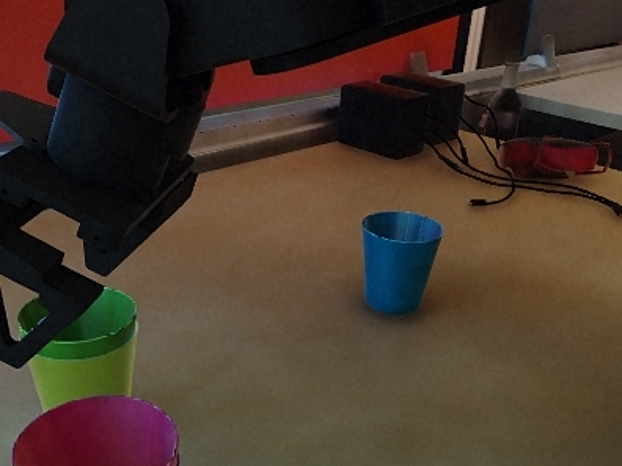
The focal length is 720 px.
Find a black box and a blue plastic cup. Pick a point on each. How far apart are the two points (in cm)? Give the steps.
Black box: at (369, 102), depth ≈ 117.3 cm
Blue plastic cup: at (413, 251), depth ≈ 66.5 cm
Gap across the image ≈ 27.2 cm
Depth gap = 117.3 - 66.5 = 50.8 cm
Distance = √(gap across the image² + depth gap²) = √(27.2² + 50.8²) = 57.6 cm
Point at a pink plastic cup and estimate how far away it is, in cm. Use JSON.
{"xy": [73, 458], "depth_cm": 38.6}
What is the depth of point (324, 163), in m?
1.140
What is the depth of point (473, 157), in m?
1.213
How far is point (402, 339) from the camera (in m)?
0.669
